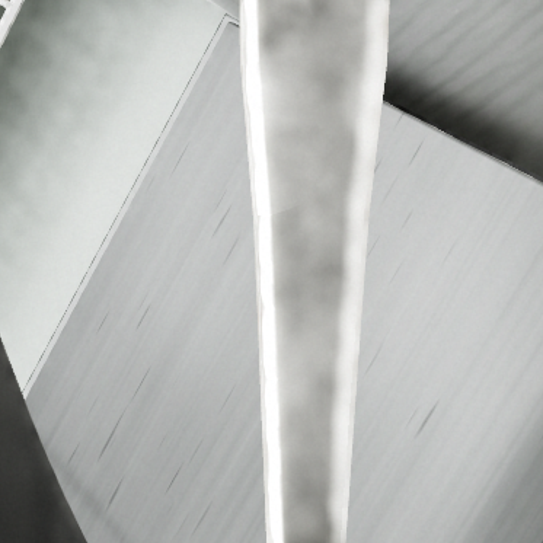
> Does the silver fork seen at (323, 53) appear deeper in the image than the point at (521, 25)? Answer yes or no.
no
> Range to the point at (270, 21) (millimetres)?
102
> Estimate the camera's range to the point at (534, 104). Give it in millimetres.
262
